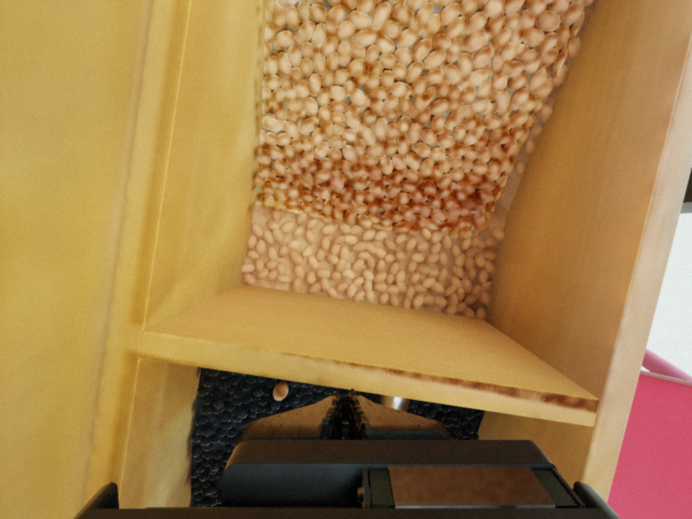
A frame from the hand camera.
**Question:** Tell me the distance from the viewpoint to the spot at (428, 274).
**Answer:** ~35.5 cm.

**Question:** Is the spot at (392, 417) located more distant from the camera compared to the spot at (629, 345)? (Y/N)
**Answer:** N.

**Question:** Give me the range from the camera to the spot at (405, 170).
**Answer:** ~33.5 cm.

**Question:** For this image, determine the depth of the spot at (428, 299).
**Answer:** ~35.2 cm.

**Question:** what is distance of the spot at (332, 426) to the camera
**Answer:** ~10.3 cm.

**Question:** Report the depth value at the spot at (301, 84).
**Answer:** ~30.4 cm.

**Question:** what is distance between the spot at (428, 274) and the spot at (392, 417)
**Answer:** ~26.4 cm.

